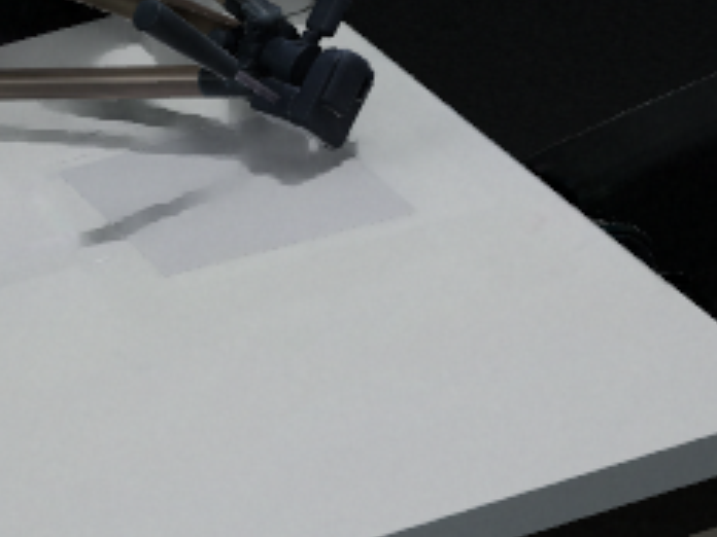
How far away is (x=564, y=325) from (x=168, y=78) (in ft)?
1.162

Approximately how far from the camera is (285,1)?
2594 millimetres

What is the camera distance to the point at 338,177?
7.698 ft

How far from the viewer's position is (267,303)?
2210 millimetres

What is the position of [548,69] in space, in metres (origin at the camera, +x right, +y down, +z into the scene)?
(0.201, -0.211, 4.270)

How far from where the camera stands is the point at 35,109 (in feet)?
8.138

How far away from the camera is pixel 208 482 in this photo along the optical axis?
2.037m

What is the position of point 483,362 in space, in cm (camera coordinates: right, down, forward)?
(6.6, 5.0, 212.3)

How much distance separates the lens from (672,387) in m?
2.078

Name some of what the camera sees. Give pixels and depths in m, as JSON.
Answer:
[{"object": "tripod", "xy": [233, 54], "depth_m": 2.387}]

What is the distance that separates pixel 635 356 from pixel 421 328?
12.3 cm

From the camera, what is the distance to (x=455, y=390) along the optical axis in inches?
82.63

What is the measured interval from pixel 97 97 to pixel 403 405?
0.411m

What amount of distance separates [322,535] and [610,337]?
23.6 cm

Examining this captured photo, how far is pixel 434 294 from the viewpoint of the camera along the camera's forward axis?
86.59 inches
